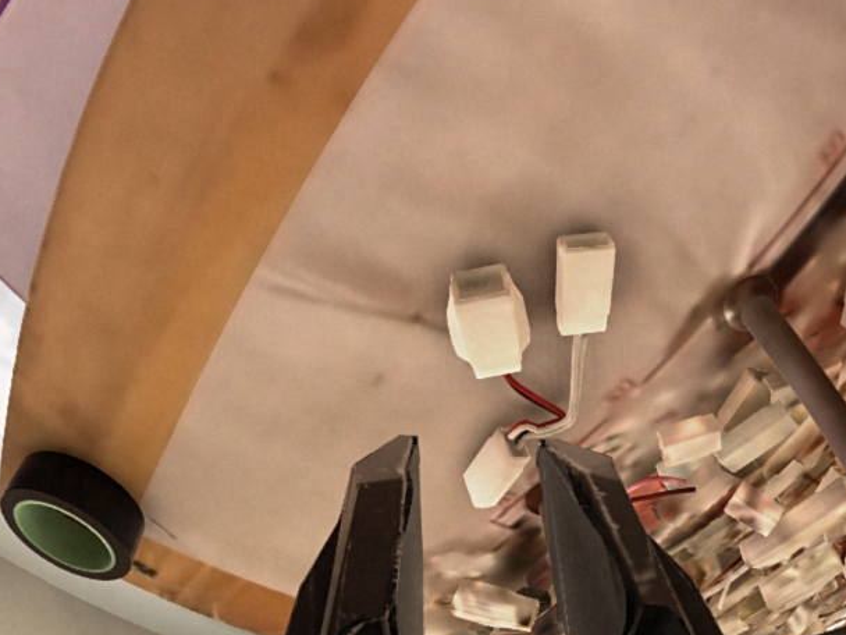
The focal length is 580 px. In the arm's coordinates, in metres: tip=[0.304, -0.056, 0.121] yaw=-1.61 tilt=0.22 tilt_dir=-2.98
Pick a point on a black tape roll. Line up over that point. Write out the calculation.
Black tape roll: at (74, 542)
Where the gripper would land: (465, 347)
Error right in the picture ≈ -0.145 m
Error up in the picture ≈ -0.098 m
Picture right, in the arm's axes = (cos(yaw), sin(yaw)) = (cos(-1.61), sin(-1.61)) = (-0.039, -0.999)
Picture up, in the arm's axes = (-sin(yaw), cos(yaw)) = (0.999, -0.039)
Move = error right × picture right + error up × picture up = -0.145 × (-0.039, -0.999) + (-0.098) × (0.999, -0.039) = (-0.092, 0.149) m
Goal = tip + move = (0.304, -0.056) + (-0.092, 0.149) = (0.212, 0.093) m
Length of the move = √((-0.092)² + 0.149²) = 0.175 m
Lined up already (within 0.02 m)? 0.175 ≥ 0.02, so no
